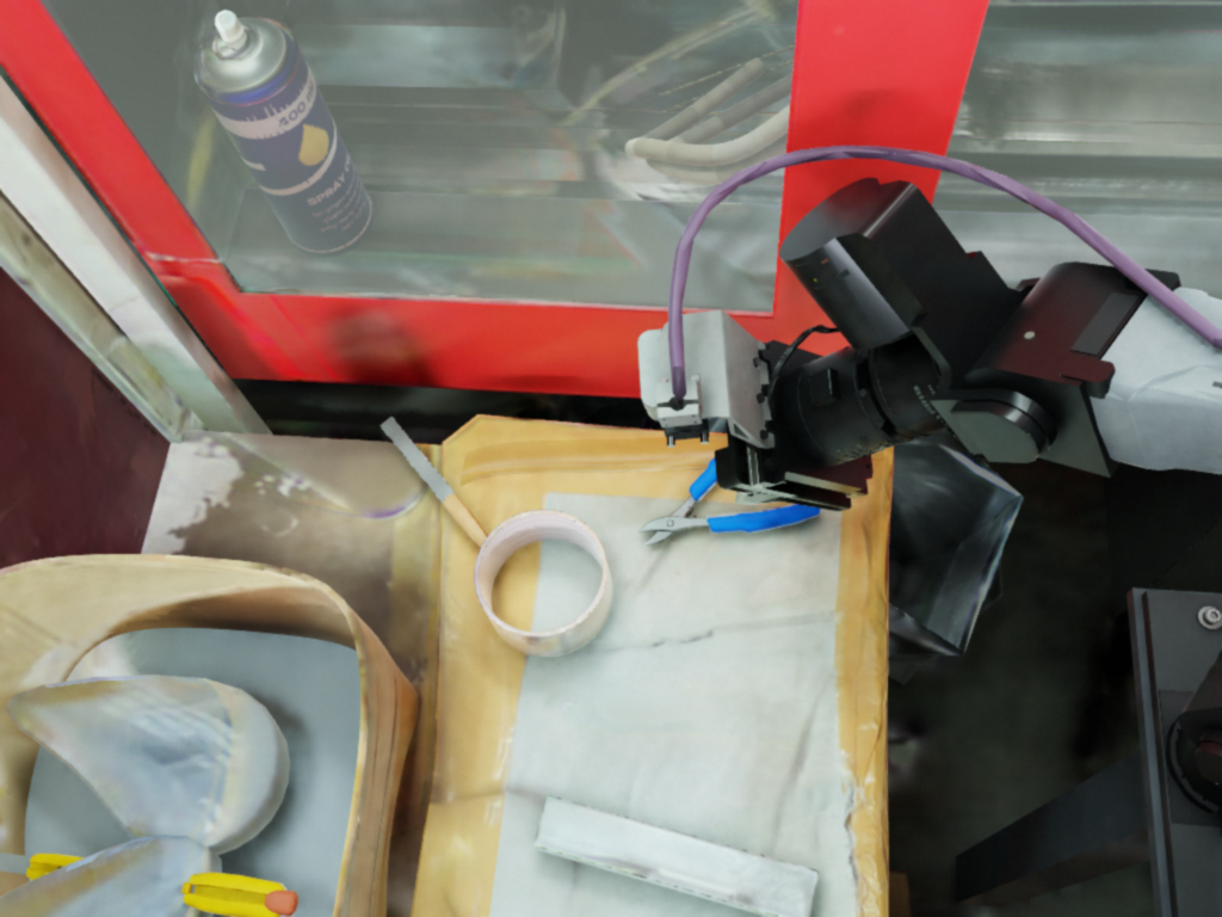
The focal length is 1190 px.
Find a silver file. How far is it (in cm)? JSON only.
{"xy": [469, 525], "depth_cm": 82.5}
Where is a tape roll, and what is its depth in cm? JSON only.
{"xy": [500, 551], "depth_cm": 80.9}
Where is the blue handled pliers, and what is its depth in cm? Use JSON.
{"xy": [741, 523], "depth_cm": 81.5}
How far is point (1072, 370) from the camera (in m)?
0.476
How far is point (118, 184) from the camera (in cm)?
69.8
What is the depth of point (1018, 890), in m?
1.199
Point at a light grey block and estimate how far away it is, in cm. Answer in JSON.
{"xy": [760, 890], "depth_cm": 70.4}
